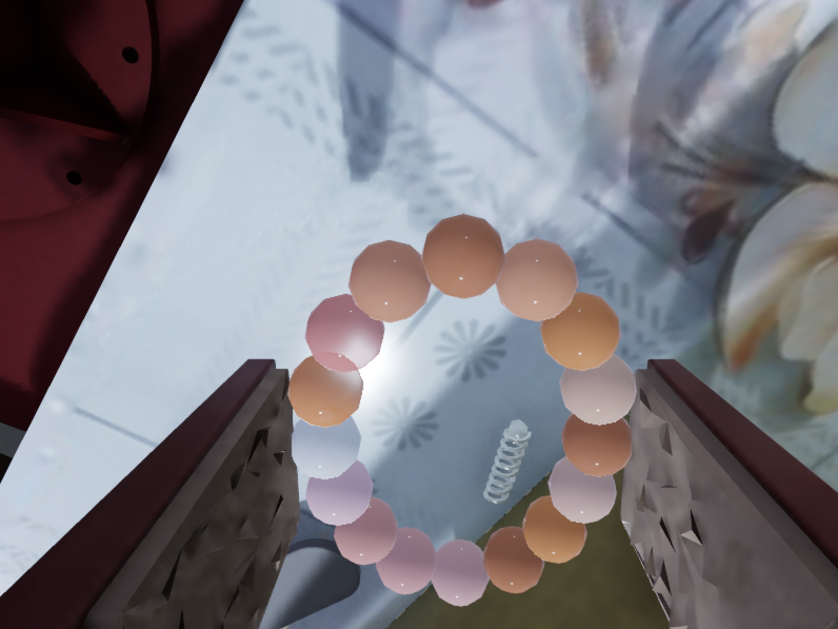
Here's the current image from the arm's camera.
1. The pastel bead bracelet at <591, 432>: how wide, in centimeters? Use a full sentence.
The pastel bead bracelet at <591, 432> measures 4.1 centimeters across.
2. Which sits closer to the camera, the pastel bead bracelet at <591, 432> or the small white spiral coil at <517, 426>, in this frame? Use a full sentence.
Between the pastel bead bracelet at <591, 432> and the small white spiral coil at <517, 426>, the one more in the foreground is the pastel bead bracelet.
